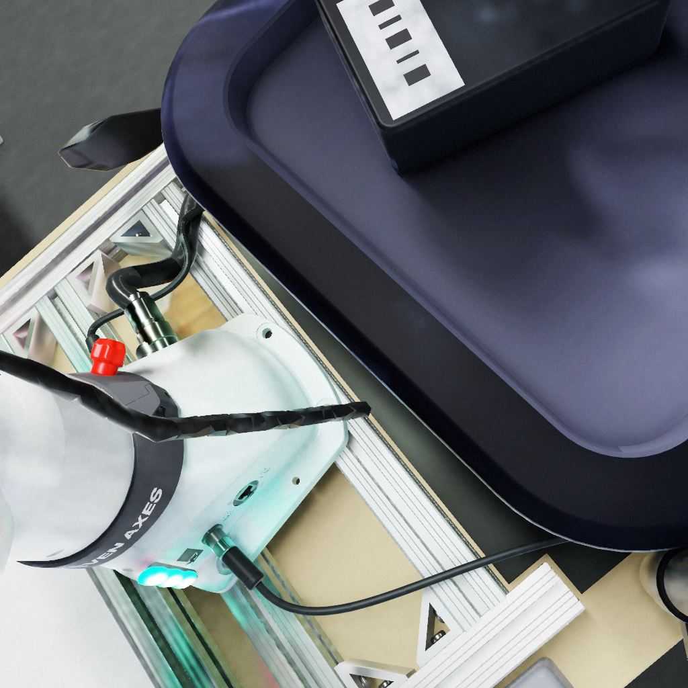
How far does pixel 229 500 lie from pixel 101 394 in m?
0.203

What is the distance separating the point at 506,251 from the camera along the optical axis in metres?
0.404

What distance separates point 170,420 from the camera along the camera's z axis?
382mm

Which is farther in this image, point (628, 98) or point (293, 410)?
point (293, 410)

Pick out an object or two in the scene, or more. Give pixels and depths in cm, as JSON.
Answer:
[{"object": "thin cord", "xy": [181, 224], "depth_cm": 62.4}]

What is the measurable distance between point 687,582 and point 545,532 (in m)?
0.239

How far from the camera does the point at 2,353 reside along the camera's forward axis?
291 mm

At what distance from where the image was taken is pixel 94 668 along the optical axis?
0.579 m

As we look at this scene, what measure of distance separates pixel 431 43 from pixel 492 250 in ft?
0.356

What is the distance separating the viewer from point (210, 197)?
0.426 meters

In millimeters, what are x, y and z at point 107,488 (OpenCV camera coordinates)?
(-132, 81, 427)

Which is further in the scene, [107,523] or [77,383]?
[107,523]

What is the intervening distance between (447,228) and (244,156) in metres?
0.119

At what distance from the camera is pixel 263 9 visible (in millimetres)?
444

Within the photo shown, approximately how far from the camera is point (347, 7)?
0.394m

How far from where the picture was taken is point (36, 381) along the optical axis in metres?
0.306

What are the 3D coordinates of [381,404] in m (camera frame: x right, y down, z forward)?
(0.029, 0.047, 0.603)

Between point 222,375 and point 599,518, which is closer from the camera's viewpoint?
point 599,518
